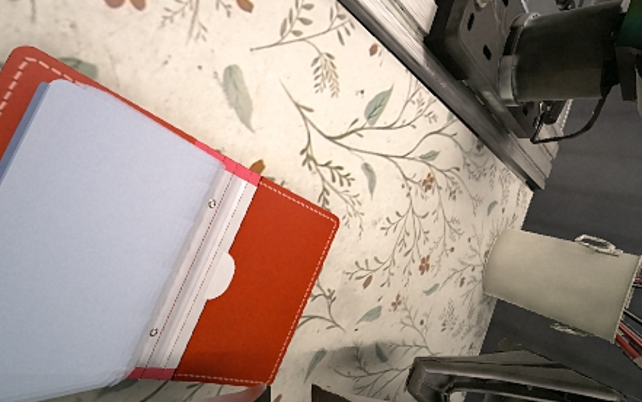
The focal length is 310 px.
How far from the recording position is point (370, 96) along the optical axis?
0.200 metres

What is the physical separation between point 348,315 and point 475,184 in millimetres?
197

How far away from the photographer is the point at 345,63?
179mm

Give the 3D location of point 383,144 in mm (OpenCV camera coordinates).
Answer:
(38, -38, 219)

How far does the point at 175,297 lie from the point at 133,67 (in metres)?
0.094

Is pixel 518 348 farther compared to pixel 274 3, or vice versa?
pixel 518 348

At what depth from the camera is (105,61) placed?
0.323ft

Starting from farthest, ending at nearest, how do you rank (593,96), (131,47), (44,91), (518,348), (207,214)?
(593,96), (518,348), (207,214), (131,47), (44,91)

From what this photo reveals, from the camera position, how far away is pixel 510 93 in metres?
0.273

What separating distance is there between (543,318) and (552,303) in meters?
0.170

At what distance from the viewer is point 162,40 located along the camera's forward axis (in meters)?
0.110

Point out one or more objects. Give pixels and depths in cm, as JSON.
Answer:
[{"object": "red card holder", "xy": [42, 293], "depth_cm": 7.8}, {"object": "pen cup", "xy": [604, 273], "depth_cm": 34.2}]

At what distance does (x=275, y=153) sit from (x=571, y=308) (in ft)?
1.185

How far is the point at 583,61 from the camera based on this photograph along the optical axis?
0.236 m

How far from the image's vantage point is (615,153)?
49.2cm

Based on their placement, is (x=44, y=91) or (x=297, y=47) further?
(x=297, y=47)

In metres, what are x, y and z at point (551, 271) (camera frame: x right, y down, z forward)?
(0.235, 0.075, 0.364)

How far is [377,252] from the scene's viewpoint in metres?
0.241
